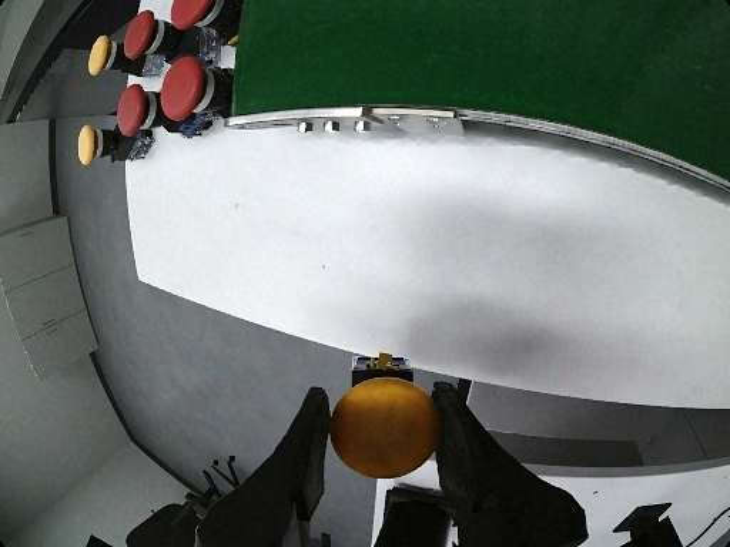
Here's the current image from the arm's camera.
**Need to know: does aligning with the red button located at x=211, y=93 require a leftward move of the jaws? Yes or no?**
yes

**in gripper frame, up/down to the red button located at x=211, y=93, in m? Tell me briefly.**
0.119 metres up in the wrist view.

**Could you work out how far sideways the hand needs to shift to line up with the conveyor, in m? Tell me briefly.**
Maybe 0.019 metres to the left.

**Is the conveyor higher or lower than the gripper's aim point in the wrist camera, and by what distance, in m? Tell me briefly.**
0.096 metres up.

